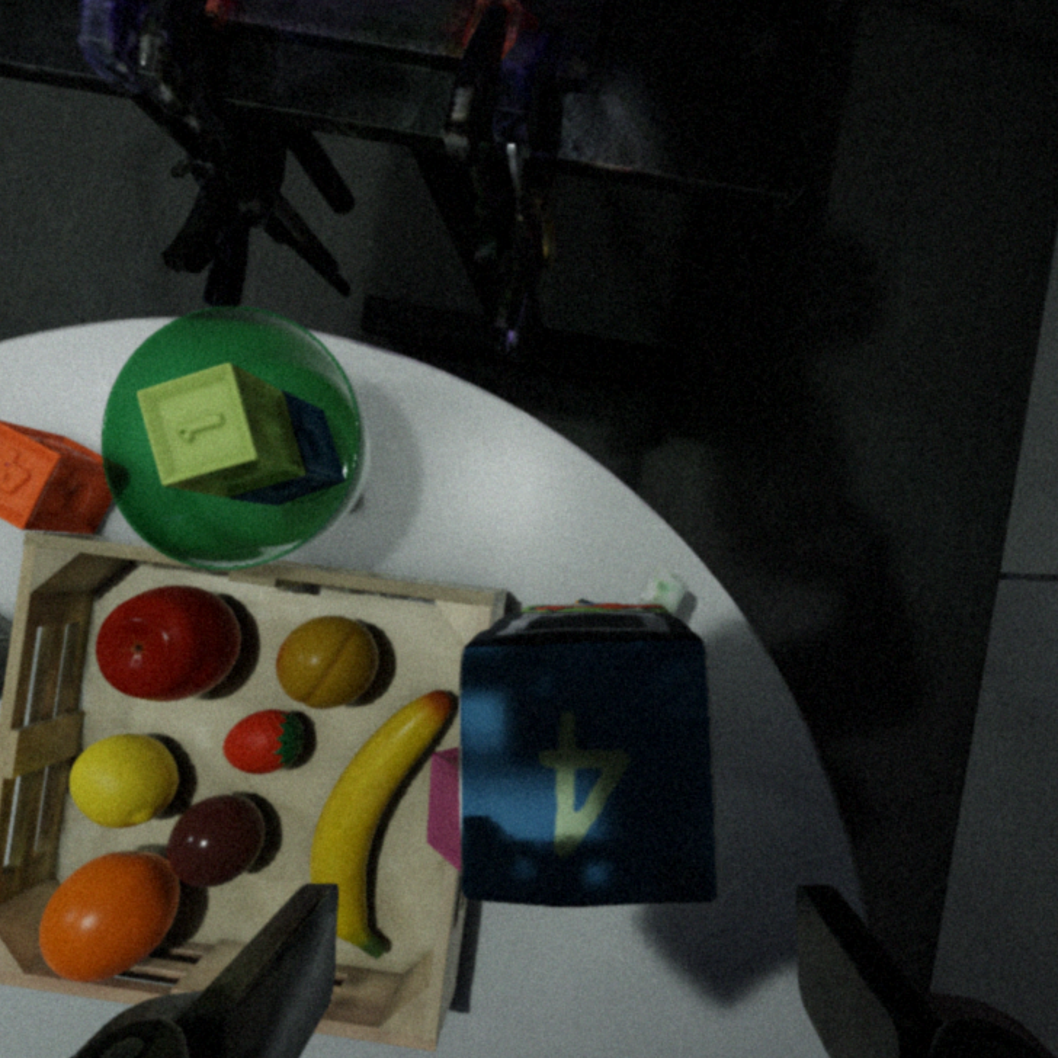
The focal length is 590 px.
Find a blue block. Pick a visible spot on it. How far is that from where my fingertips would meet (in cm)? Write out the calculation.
Where the fingertips would meet: pixel (570, 893), depth ≈ 12.5 cm
Blue block: pixel (541, 818), depth ≈ 17.6 cm
Forward = object depth - fingertip depth = 17.6 - 12.5 = 5.1 cm
Right of the fingertips ≈ -1.0 cm
Down from the fingertips ≈ 0.7 cm
Straight-line distance = √(forward² + right² + down²) = √(5.1² + (-1.0)² + 0.7²) = 5.2 cm
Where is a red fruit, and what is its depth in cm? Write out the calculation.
Pixel: (159, 657)
Edges: (168, 586), (168, 701)
Size in the image = 701 - 586 = 115 px
Actual size ≈ 7.3 cm
Distance = focal length · actual size / size in the image = 590 · 7.3 / 115 = 37.5 cm
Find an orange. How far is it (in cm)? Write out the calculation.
Pixel: (86, 941)
Edges: (69, 875), (148, 954)
Size in the image = √((148 - 69)² + (954 - 875)²) = 112 px
Actual size ≈ 6.9 cm
Distance = focal length · actual size / size in the image = 590 · 6.9 / 112 = 36.3 cm
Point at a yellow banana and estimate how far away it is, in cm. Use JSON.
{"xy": [371, 763], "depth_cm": 38.0}
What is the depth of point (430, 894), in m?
0.410
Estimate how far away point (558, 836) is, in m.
0.176
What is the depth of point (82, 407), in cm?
43.0
